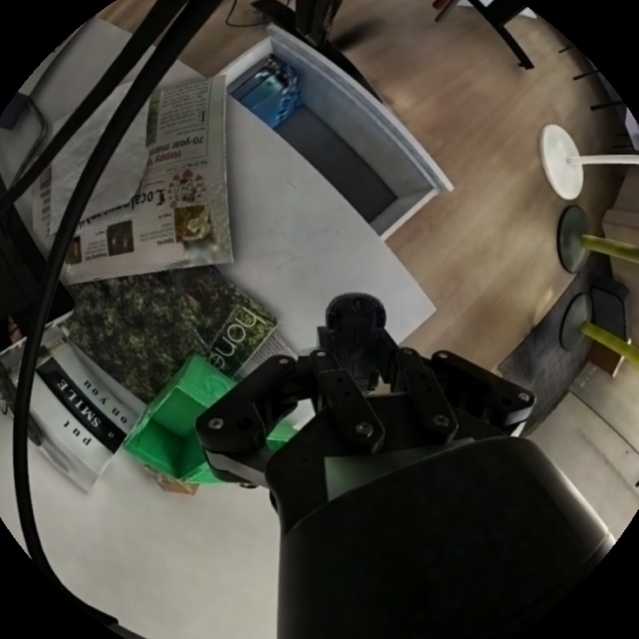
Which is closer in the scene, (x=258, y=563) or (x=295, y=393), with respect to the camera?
(x=295, y=393)

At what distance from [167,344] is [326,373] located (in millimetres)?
206

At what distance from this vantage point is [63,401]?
0.609 feet

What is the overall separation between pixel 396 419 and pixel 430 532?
5.9 cm

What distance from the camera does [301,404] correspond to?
0.272 metres

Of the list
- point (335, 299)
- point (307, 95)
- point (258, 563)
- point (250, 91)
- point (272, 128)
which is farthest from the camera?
point (272, 128)

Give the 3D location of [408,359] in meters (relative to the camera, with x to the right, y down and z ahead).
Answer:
(0.043, 0.019, 0.118)

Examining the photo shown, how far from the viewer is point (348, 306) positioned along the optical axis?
0.468 ft

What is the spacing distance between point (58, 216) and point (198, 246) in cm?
19.6

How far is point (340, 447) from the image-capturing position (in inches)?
2.75

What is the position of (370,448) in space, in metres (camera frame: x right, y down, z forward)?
(0.014, 0.036, 0.065)

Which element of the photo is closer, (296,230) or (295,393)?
(295,393)

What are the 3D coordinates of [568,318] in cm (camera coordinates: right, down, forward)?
(130.1, -0.2, 90.7)

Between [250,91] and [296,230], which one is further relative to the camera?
[250,91]

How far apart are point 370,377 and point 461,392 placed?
0.202 ft

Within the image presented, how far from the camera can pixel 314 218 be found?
20.7 centimetres

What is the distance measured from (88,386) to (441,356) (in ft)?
1.254

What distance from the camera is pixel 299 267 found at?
221 millimetres

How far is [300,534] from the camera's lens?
0.036 metres

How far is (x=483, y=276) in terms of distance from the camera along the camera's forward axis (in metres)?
0.851

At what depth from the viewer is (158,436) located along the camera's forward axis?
243mm

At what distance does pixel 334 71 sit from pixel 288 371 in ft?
1.710

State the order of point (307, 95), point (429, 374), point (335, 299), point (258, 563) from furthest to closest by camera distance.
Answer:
point (307, 95)
point (258, 563)
point (335, 299)
point (429, 374)
